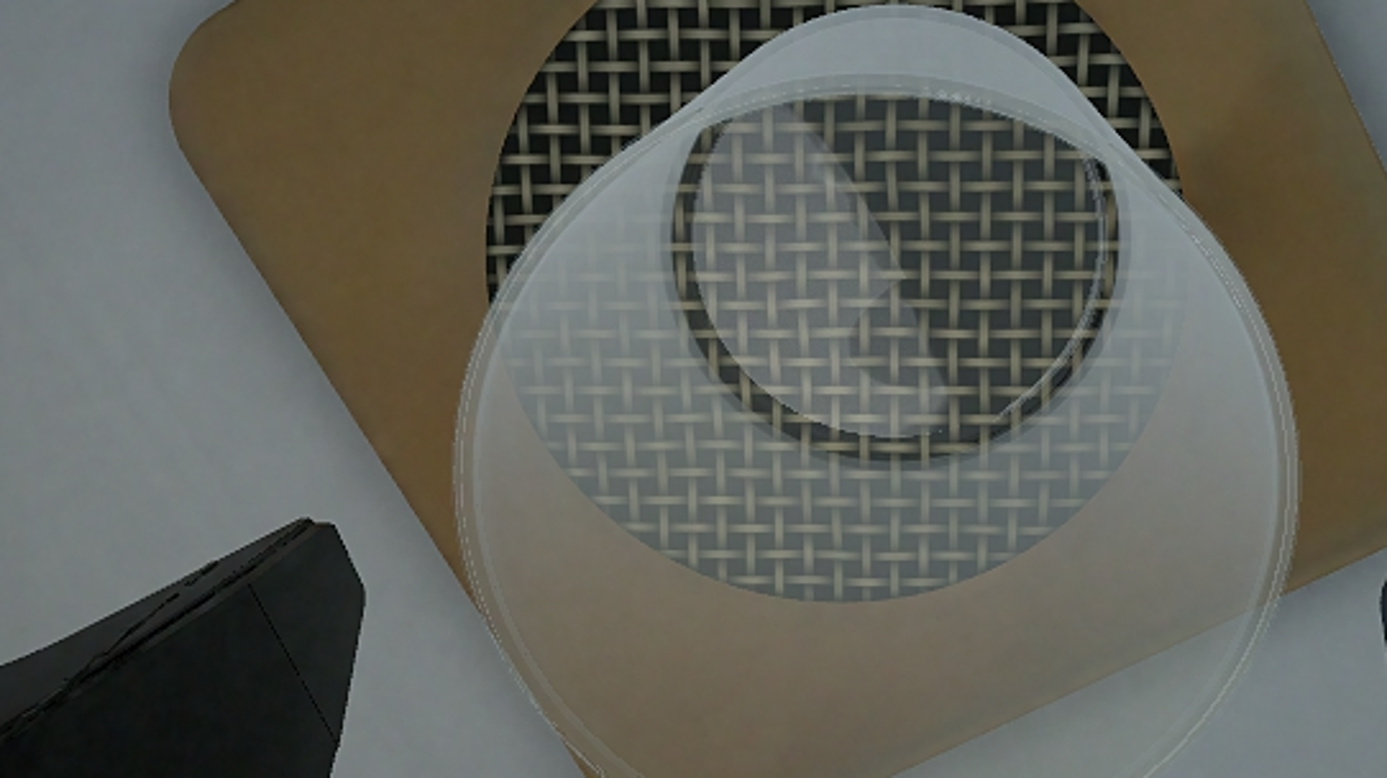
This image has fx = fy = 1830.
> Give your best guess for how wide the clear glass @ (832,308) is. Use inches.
2.7
